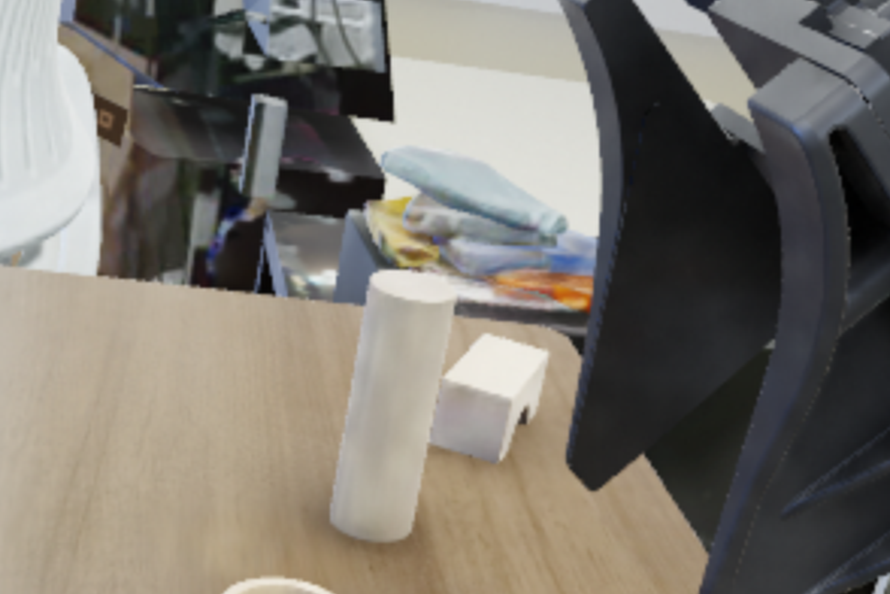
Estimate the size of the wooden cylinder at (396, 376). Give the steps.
Real size ≈ 9.4 cm
Edges: (366, 542), (415, 273)
Size in pixels = √((415 - 366)² + (542 - 273)²) = 273 px
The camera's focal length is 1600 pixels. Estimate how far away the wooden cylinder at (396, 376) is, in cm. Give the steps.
Depth = focal length × real size / size in pixels = 1600 × 9.4 / 273 = 55.1 cm
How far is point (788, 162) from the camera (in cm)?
27.3
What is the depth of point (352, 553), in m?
0.54
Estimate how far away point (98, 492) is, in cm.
55.1
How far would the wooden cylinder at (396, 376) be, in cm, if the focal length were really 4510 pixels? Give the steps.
Depth = focal length × real size / size in pixels = 4510 × 9.4 / 273 = 155.3 cm
